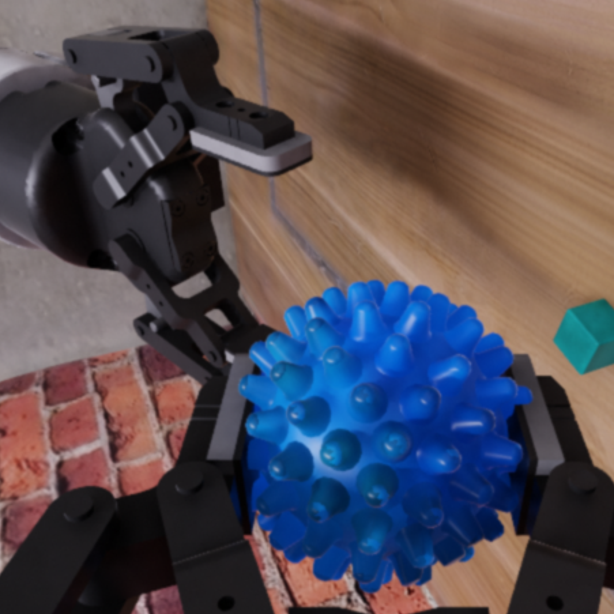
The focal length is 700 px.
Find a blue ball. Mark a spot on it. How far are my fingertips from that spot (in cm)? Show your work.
Where the fingertips would meet: pixel (381, 391), depth ≈ 16.7 cm
Blue ball: pixel (419, 436), depth ≈ 13.0 cm
Forward = object depth − fingertip depth = 13.0 − 16.7 = -3.7 cm
Right of the fingertips ≈ 0.6 cm
Down from the fingertips ≈ 0.6 cm
Total distance = √(forward² + right² + down²) = √((-3.7)² + 0.6² + 0.6²) = 3.8 cm
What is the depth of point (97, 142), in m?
0.274
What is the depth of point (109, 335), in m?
1.165
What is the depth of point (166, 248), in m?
0.279
